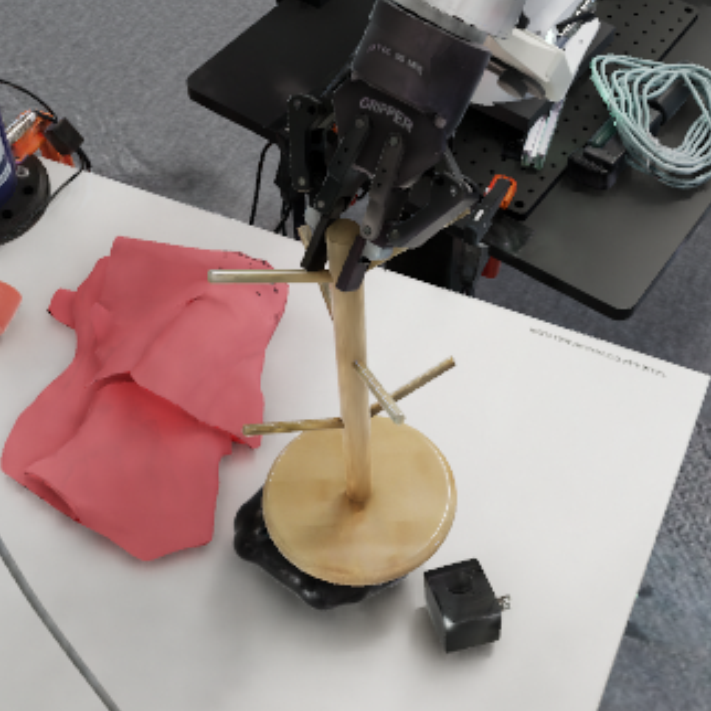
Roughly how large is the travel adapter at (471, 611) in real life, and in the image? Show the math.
True span ≈ 7.5 cm
Endpoints: (457, 561), (480, 644)
Span in pixels = √((480 − 457)² + (644 − 561)²) = 86 px
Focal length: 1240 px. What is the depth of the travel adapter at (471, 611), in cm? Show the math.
Depth = focal length × true span ÷ span in pixels = 1240 × 7.5 ÷ 86 = 108.1 cm
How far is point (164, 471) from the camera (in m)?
1.129
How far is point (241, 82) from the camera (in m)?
1.455
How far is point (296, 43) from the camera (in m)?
1.505
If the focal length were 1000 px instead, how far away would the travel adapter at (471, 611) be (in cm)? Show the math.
Depth = focal length × true span ÷ span in pixels = 1000 × 7.5 ÷ 86 = 87.2 cm
